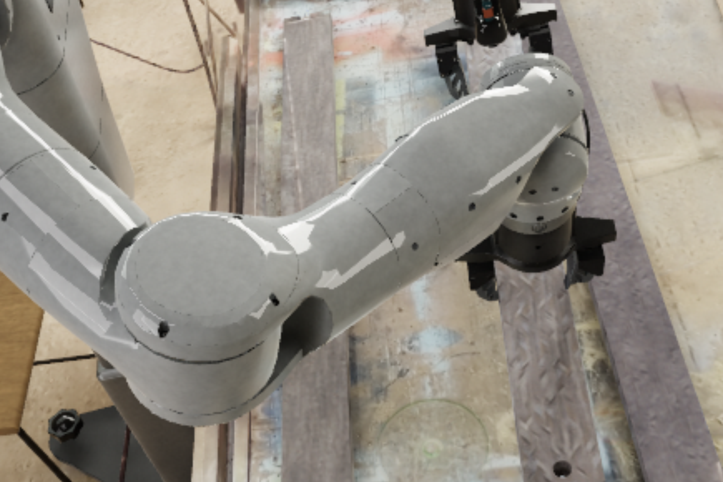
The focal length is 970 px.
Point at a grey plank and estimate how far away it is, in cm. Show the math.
Location: (575, 454)
Opposite edges: (510, 383), (584, 372)
Size in the image = sqrt((584 - 510)^2 + (383 - 372)^2) = 75 px
Physical size ≈ 7.0 cm
Depth = focal length * physical size / size in the image = 970 * 7.0 / 75 = 90.5 cm
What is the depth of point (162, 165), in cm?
240.0
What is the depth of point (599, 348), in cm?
104.2
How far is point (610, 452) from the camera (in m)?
0.964
